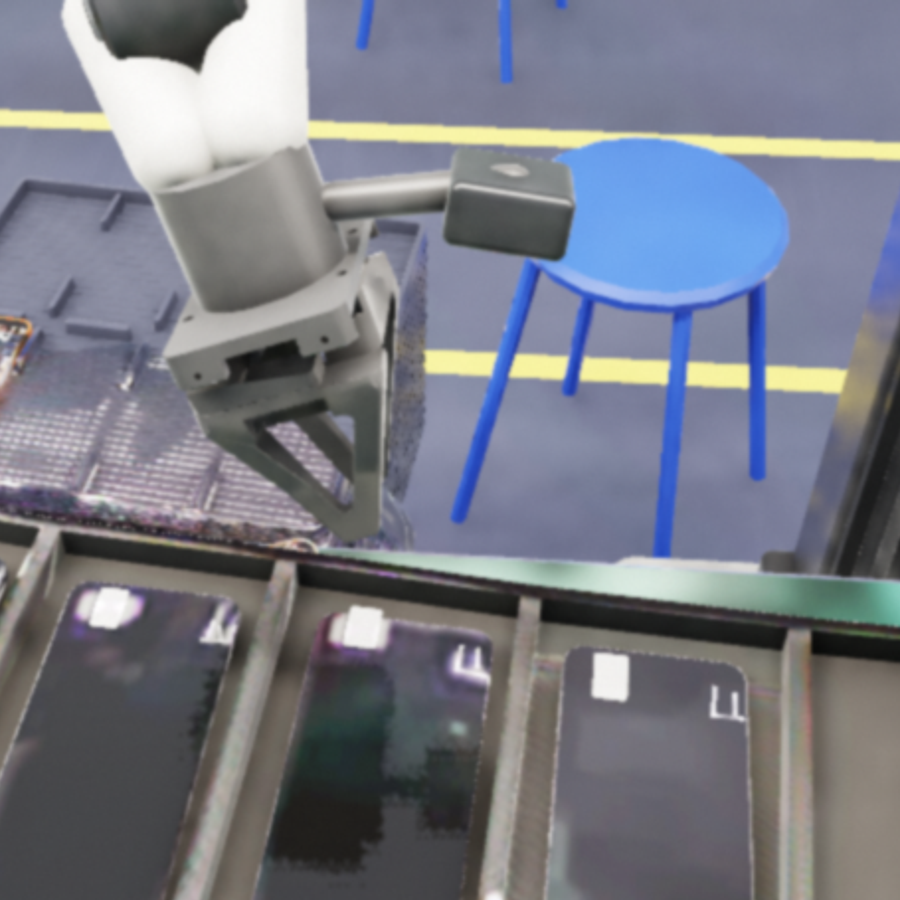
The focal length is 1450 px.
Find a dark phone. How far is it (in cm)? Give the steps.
Location: (390, 831)
Edges: (283, 767), (474, 792)
Size in the image = sqrt((474 - 283)^2 + (792 - 767)^2) = 193 px
Real size ≈ 7.4 cm
Depth = focal length * real size / size in the image = 1450 * 7.4 / 193 = 55.6 cm
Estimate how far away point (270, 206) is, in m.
0.48
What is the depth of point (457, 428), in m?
2.09
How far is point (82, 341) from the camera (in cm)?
114.1
